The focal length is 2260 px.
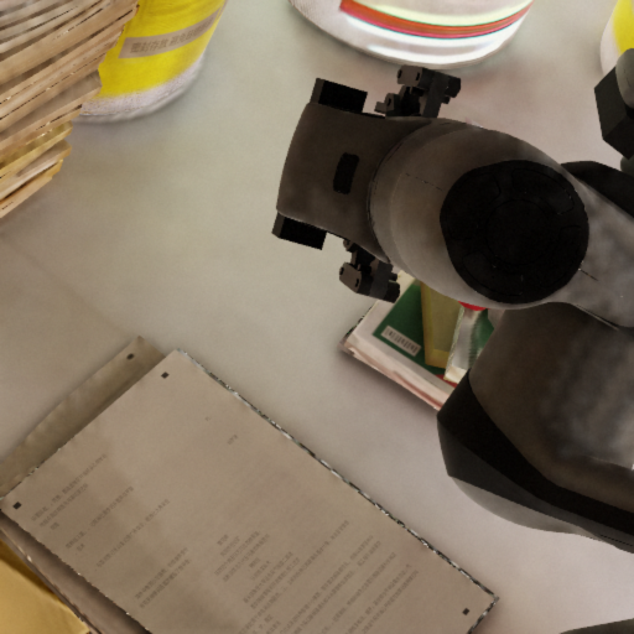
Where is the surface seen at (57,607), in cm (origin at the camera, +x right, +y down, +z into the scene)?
(-11.9, 13.4, 103.8)

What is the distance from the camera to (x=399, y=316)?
1763 mm

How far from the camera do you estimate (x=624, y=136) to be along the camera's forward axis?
160.6 centimetres

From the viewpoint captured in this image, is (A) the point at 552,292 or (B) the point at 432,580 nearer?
(A) the point at 552,292

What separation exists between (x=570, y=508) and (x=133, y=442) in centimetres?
56.2

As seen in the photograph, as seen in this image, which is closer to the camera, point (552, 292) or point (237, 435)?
point (552, 292)

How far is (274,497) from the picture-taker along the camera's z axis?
1.609m

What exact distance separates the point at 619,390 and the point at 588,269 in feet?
0.246

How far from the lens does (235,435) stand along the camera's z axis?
1634 millimetres

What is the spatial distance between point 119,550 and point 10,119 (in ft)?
1.025

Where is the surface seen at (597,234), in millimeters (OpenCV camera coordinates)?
(135, -40, 1089)

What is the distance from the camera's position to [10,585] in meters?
1.038

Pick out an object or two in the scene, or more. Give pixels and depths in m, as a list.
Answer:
- printed sheet (177, 471): 1.595 m

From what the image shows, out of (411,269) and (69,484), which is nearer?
(411,269)

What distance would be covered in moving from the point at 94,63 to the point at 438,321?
33.4 cm

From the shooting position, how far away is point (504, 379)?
3.745 ft

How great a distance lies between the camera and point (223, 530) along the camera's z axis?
157.4 centimetres

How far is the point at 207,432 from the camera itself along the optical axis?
5.338 feet
